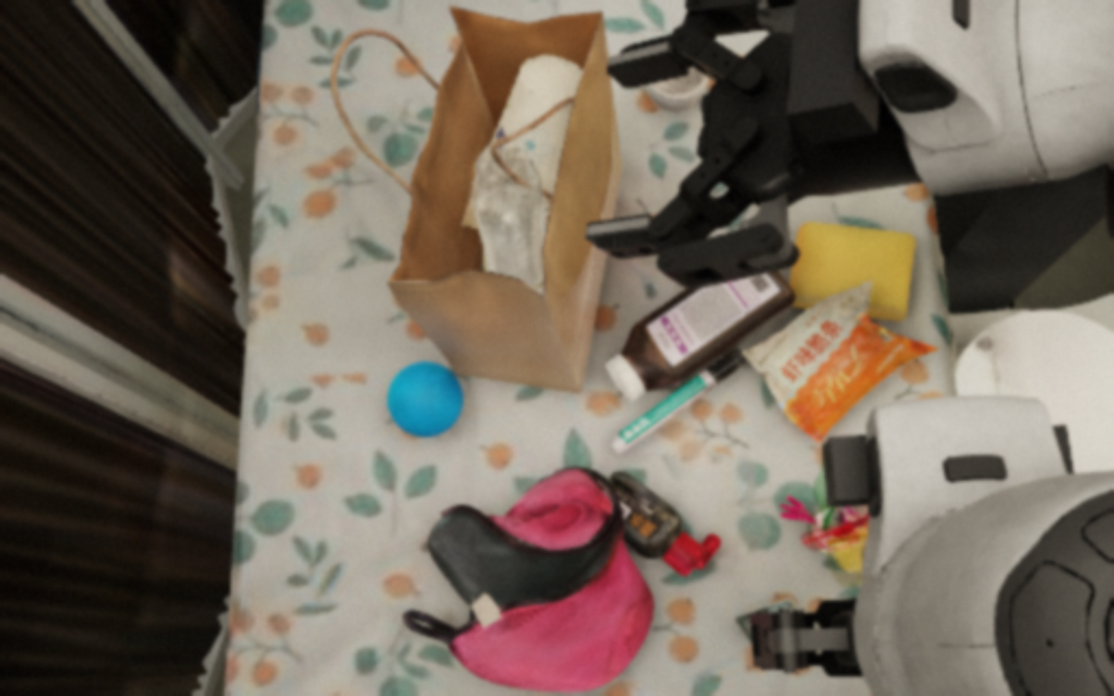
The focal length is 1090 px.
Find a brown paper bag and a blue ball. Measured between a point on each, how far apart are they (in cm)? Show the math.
Brown paper bag: pixel (551, 333), depth ≈ 76.3 cm
Blue ball: pixel (421, 405), depth ≈ 86.9 cm
Offset in the image plane ≈ 11.8 cm
Depth offset = 86.9 - 76.3 = 10.6 cm
Total distance = √(offset in the image plane² + depth offset²) = √(11.8² + 10.6²) = 15.9 cm
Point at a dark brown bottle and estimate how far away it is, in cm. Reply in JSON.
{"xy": [721, 318], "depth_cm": 88.9}
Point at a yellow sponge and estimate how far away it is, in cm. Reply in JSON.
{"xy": [864, 253], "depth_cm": 90.5}
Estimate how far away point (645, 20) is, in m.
1.01
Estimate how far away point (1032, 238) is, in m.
1.26
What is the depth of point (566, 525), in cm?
84.0
